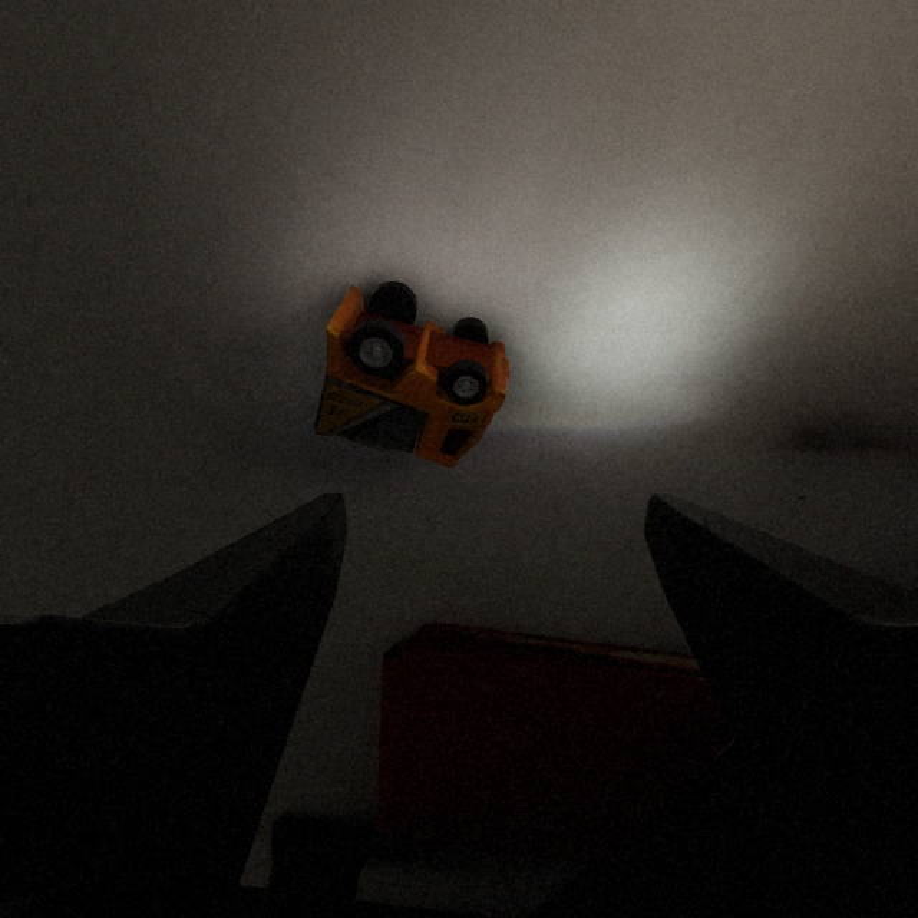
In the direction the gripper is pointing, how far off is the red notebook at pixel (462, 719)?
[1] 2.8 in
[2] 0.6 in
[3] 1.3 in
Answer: 1
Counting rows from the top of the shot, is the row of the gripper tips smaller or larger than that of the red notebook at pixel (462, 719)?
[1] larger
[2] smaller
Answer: 2
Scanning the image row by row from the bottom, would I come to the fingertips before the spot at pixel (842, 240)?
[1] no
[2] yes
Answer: 2
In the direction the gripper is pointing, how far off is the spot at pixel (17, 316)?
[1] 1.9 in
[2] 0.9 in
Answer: 1
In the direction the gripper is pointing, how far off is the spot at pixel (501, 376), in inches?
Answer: 0.9 in.
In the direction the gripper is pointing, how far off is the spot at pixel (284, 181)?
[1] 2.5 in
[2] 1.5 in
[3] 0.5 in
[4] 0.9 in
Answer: 2
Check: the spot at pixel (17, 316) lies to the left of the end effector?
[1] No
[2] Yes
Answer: 2
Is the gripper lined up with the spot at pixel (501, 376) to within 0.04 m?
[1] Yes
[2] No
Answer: 1
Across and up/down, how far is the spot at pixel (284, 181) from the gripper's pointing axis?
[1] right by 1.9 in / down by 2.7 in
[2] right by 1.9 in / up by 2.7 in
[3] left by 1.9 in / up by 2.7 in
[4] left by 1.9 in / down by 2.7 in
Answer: 3
